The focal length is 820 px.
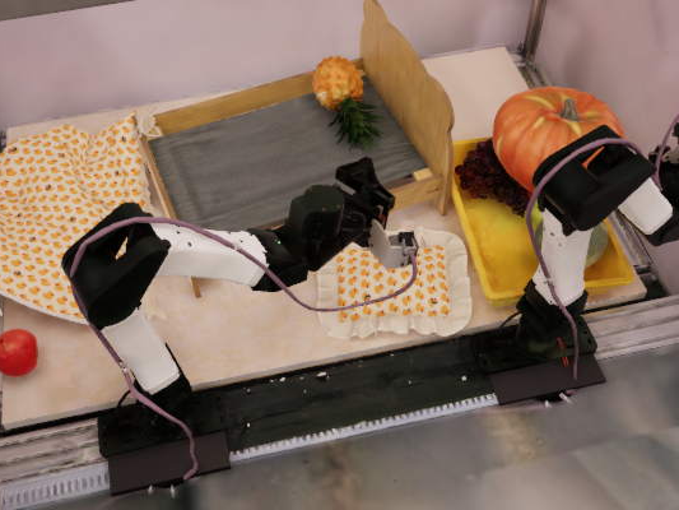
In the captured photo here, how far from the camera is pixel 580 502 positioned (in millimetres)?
1210

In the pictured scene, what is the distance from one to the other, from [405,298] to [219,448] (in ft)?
1.290

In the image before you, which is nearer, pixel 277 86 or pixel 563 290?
pixel 563 290

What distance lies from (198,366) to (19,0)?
1.055m

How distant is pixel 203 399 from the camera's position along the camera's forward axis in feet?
4.274

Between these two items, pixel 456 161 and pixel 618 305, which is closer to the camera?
pixel 618 305

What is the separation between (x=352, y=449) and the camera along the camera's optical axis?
126.5 cm

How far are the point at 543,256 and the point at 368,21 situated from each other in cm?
65.2

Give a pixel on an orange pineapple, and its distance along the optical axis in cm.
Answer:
(335, 88), 156.1 cm

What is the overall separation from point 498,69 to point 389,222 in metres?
0.513

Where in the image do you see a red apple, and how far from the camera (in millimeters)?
[18,362], 1303 millimeters

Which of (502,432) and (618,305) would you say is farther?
(618,305)

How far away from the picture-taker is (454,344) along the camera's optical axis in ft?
4.533

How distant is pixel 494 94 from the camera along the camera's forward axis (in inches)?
69.89

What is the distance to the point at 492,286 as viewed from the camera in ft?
4.777

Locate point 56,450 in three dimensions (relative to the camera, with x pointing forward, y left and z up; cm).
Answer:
(127.9, 44.2, -30.6)

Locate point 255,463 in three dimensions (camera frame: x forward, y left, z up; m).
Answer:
(1.253, 0.128, -0.317)

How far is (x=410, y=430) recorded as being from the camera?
1285 millimetres

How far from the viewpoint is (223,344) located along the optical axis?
54.60 inches
